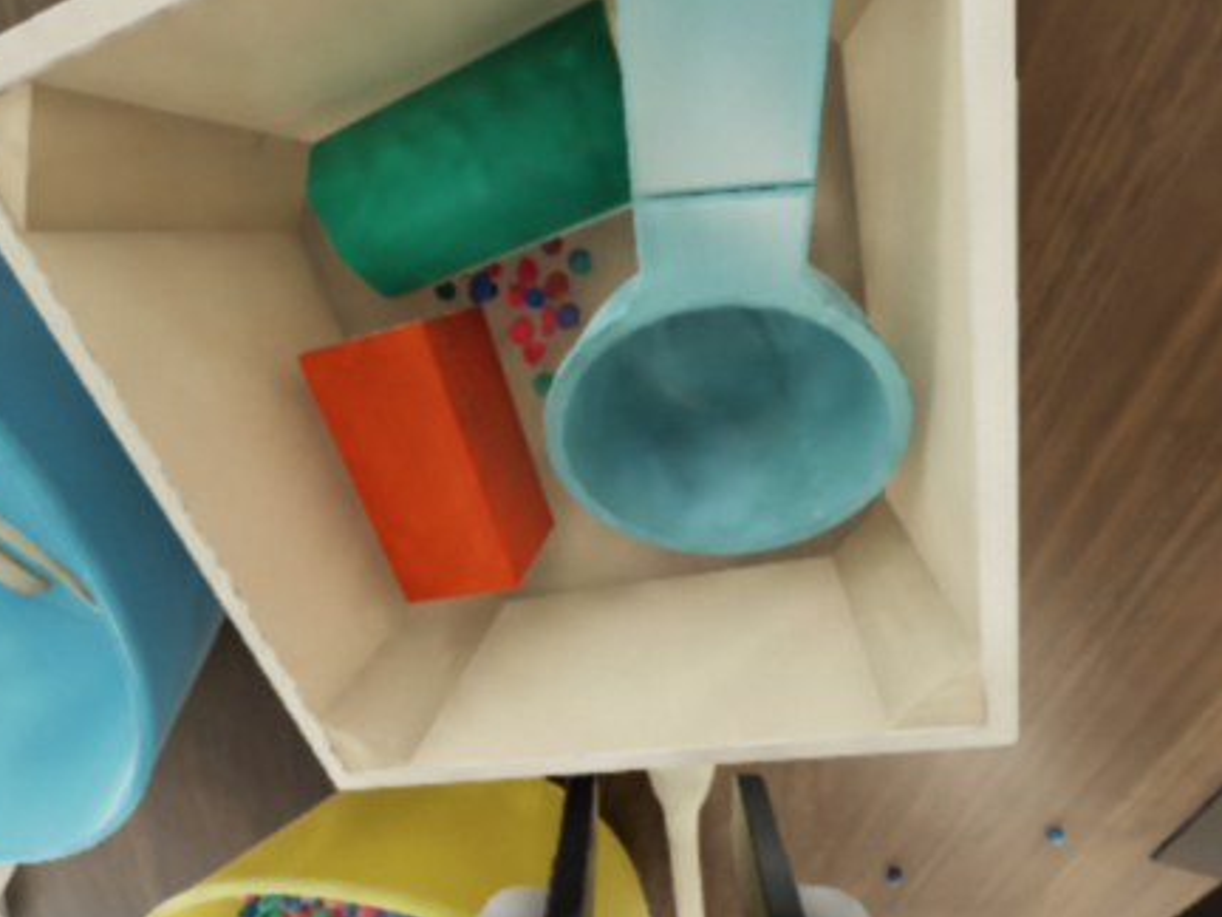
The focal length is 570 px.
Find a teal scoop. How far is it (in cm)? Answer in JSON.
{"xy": [753, 406], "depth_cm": 12.9}
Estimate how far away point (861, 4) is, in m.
0.086
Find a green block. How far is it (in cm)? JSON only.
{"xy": [470, 193], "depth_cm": 9.7}
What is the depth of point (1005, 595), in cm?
8.2
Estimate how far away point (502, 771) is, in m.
0.112
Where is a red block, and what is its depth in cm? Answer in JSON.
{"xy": [400, 389], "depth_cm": 11.2}
